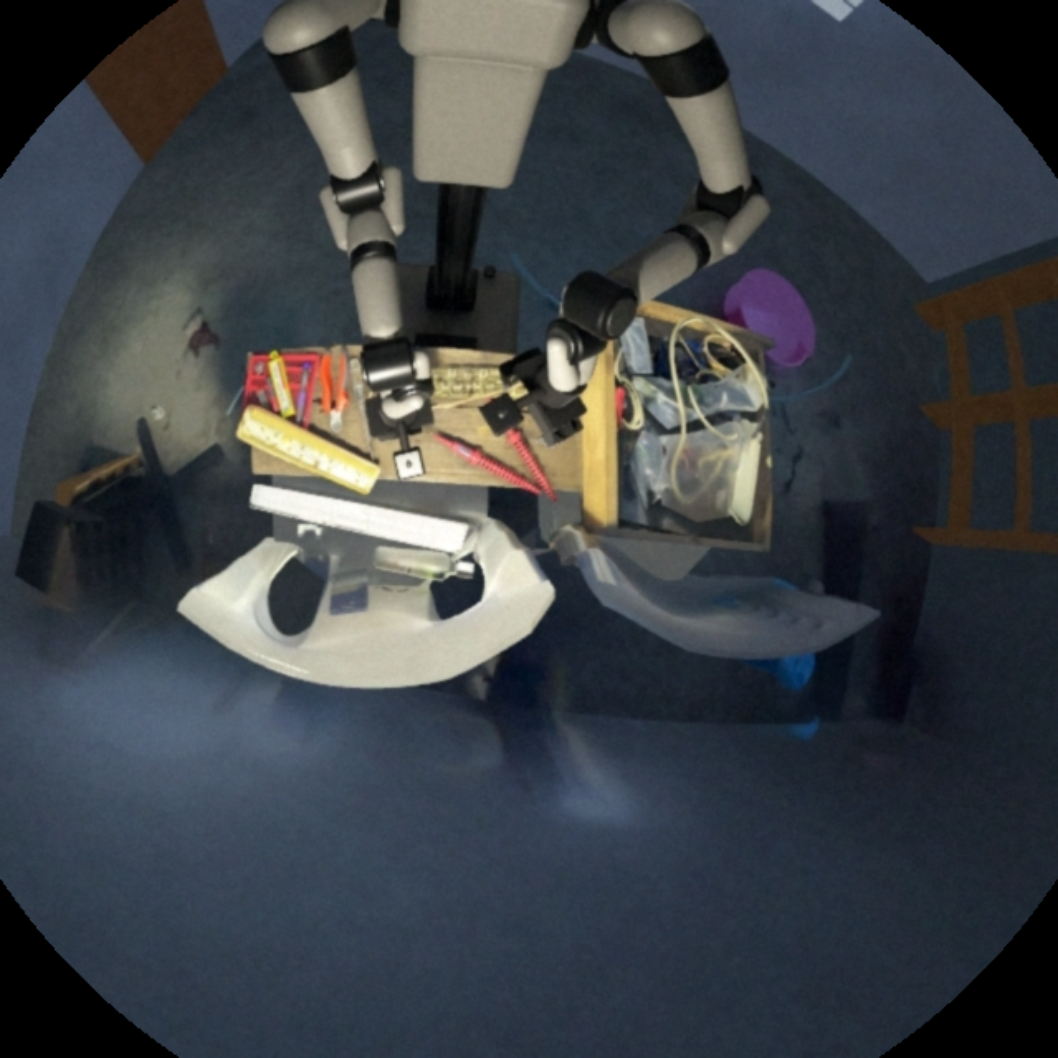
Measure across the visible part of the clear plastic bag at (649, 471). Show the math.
Physical size ≈ 12.5 cm
Edges: (641, 431), (656, 500)
Size in the image = √((656 − 641)² + (500 − 431)²) = 71 px
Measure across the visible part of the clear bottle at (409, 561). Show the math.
Physical size ≈ 16.1 cm
Edges: (373, 556), (457, 568)
Size in the image = √((457 − 373)² + (568 − 556)²) = 85 px
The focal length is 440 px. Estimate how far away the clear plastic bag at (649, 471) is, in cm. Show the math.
Depth = focal length × physical size ÷ size in the image = 440 × 12.5 ÷ 71 = 77.5 cm
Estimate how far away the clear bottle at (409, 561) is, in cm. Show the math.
Depth = focal length × physical size ÷ size in the image = 440 × 16.1 ÷ 85 = 83.3 cm
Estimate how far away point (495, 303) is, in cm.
131.5
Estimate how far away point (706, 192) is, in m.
0.413
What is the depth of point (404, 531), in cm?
79.8
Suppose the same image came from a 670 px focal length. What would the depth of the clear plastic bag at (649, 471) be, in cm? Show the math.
Depth = focal length × physical size ÷ size in the image = 670 × 12.5 ÷ 71 = 118.0 cm
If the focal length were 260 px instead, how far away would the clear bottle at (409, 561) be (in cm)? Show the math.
Depth = focal length × physical size ÷ size in the image = 260 × 16.1 ÷ 85 = 49.2 cm
